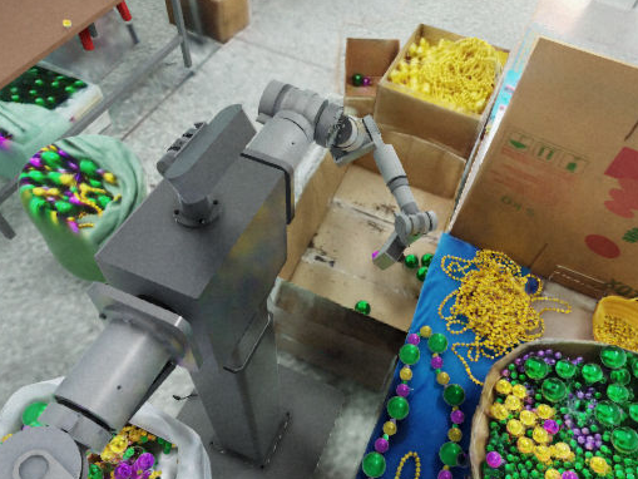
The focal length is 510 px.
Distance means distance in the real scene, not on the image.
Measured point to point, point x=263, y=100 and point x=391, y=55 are 1.95 metres apart.
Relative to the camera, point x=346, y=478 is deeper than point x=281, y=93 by 0.57 metres.
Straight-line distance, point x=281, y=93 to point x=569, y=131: 0.60 metres.
